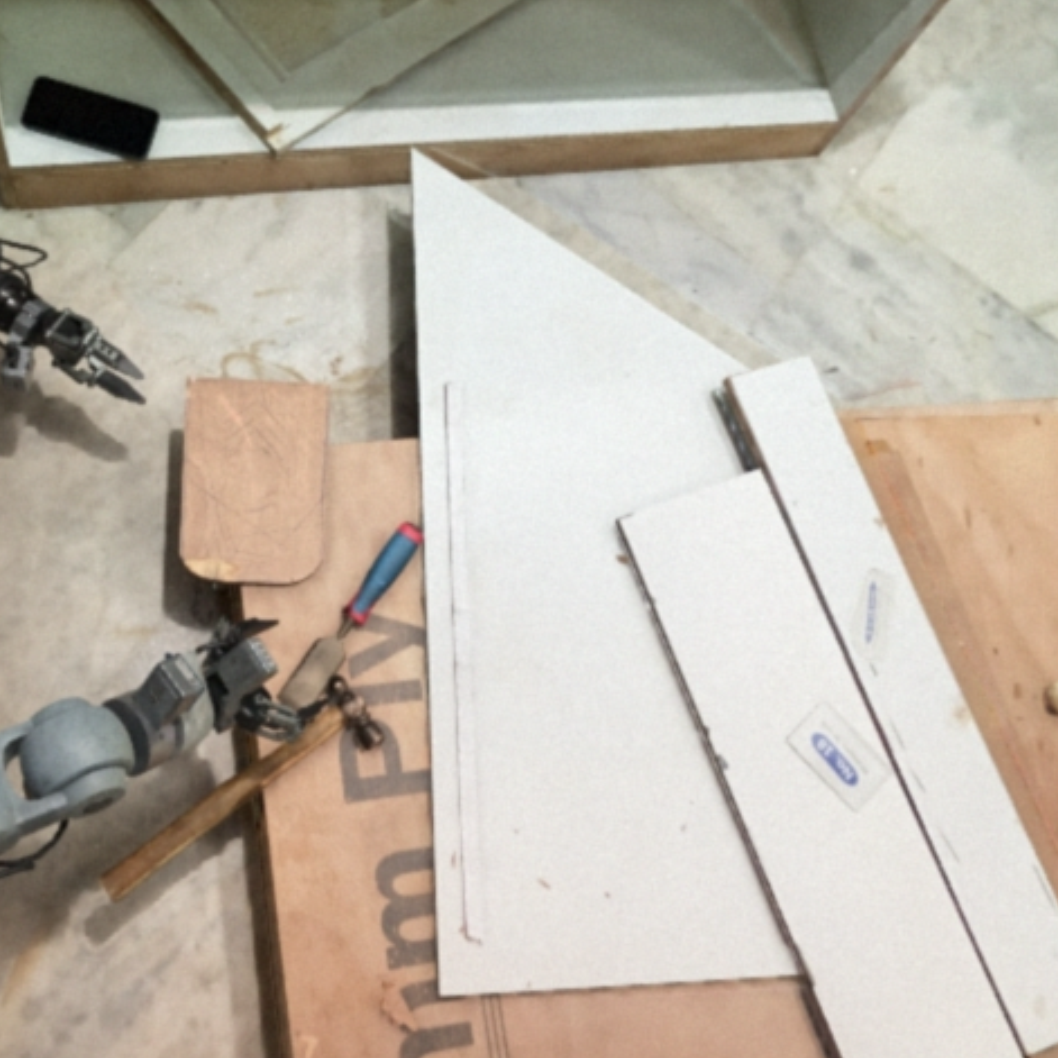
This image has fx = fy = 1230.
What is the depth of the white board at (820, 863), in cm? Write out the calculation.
True size ~ 19.8 cm
Endpoints: (768, 887), (916, 821)
Size in pixels = sqrt((916 - 768)**2 + (887 - 821)**2) = 162 px
Distance = focal length * true size / size in pixels = 1230 * 19.8 / 162 = 150.3 cm
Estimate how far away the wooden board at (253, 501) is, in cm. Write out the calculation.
True size ~ 25.7 cm
Endpoints: (250, 586), (258, 379)
Size in pixels = sqrt((258 - 250)**2 + (586 - 379)**2) = 207 px
Distance = focal length * true size / size in pixels = 1230 * 25.7 / 207 = 152.7 cm
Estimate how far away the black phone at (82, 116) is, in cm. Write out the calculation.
True size ~ 16.4 cm
Endpoints: (27, 100), (154, 137)
Size in pixels = sqrt((154 - 27)**2 + (137 - 100)**2) = 132 px
Distance = focal length * true size / size in pixels = 1230 * 16.4 / 132 = 152.8 cm
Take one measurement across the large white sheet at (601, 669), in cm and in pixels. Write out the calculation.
True size ~ 90.9 cm
Endpoints: (577, 256), (620, 986)
Size in pixels = sqrt((620 - 577)**2 + (986 - 256)**2) = 731 px
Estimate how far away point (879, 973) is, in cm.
140.0
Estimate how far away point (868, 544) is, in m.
1.545
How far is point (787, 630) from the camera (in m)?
1.495
